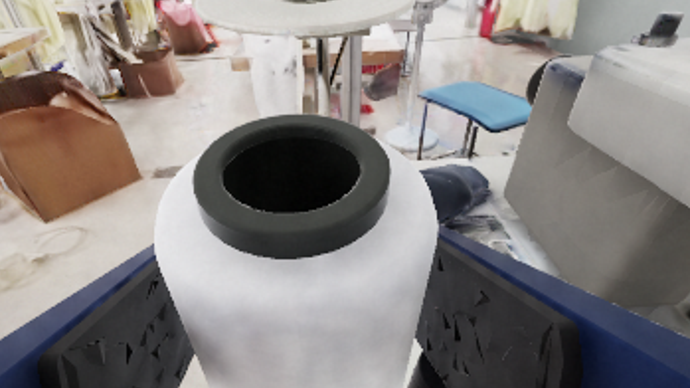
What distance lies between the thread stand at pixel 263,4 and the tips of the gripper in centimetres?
18.1
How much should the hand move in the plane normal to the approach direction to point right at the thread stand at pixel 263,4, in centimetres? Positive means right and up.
-1.6, 10.6
